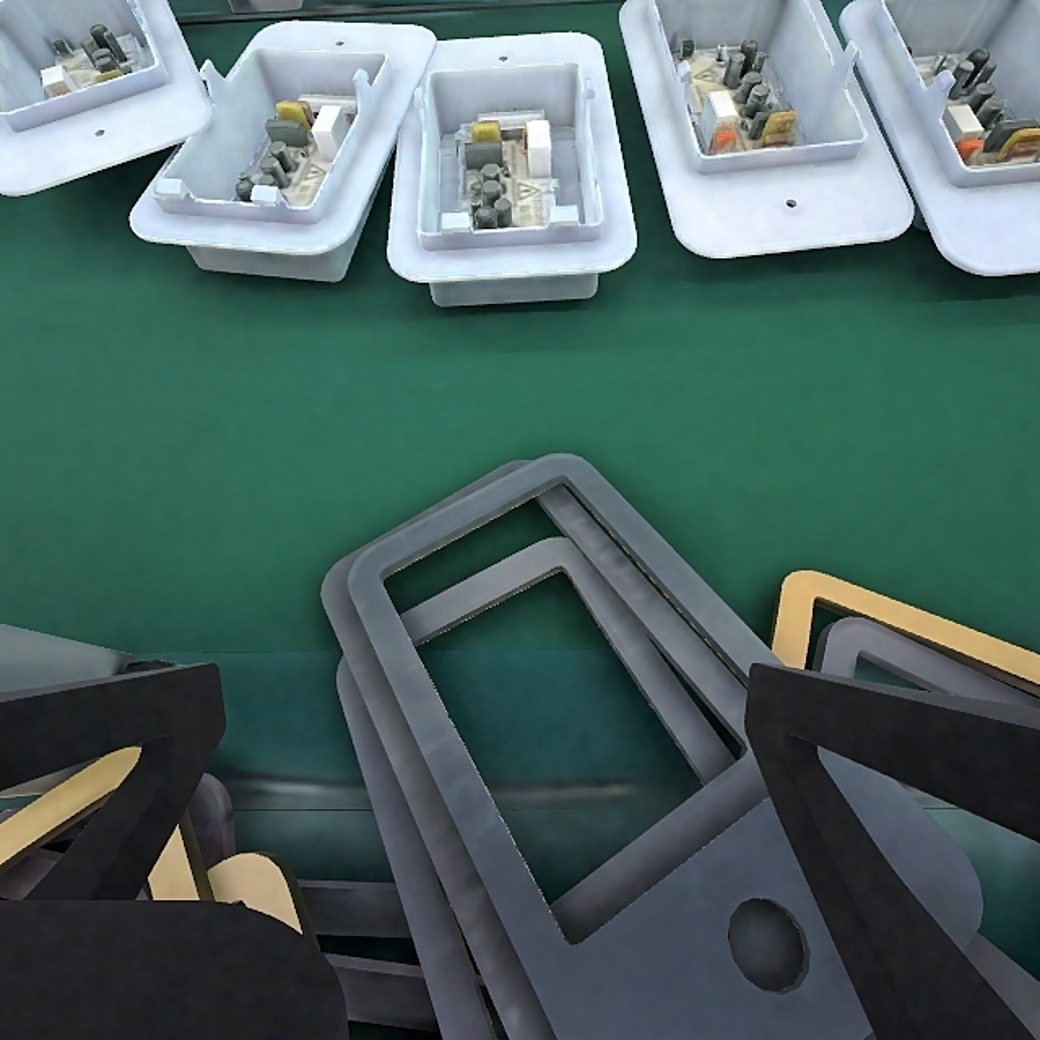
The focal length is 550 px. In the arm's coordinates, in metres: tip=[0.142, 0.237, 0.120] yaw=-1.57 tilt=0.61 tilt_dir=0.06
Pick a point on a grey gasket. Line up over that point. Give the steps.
Grey gasket: pixel (504, 582)
Going straight down, the gripper lands at: (509, 714)
Error right in the picture: about -0.001 m
Error up in the picture: about 0.044 m
Picture right, in the arm's axes = (cos(yaw), sin(yaw)) = (cos(-1.57), sin(-1.57)) = (0.001, -1.000)
Picture up, in the arm's axes = (-sin(yaw), cos(yaw)) = (1.000, 0.001)
Move = error right * picture right + error up * picture up = -0.001 * (0.001, -1.000) + 0.044 * (1.000, 0.001) = (0.044, 0.001) m
Target = tip + move = (0.142, 0.237) + (0.044, 0.001) = (0.186, 0.238) m
Distance to move = sqrt(0.044^2 + 0.001^2) = 0.044 m
Lined up already (within 0.02 m)? 0.044 >= 0.02, so no
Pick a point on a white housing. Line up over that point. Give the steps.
White housing: pixel (264, 215)
Going straight down, the gripper lands at: (509, 714)
Error right in the picture: about -0.103 m
Error up in the picture: about 0.196 m
Picture right, in the arm's axes = (cos(yaw), sin(yaw)) = (cos(-1.57), sin(-1.57)) = (0.001, -1.000)
Picture up, in the arm's axes = (-sin(yaw), cos(yaw)) = (1.000, 0.001)
Move = error right * picture right + error up * picture up = -0.103 * (0.001, -1.000) + 0.196 * (1.000, 0.001) = (0.196, 0.103) m
Target = tip + move = (0.142, 0.237) + (0.196, 0.103) = (0.338, 0.340) m
Distance to move = sqrt(0.196^2 + 0.103^2) = 0.221 m
Lined up already (within 0.02 m)? 0.221 >= 0.02, so no
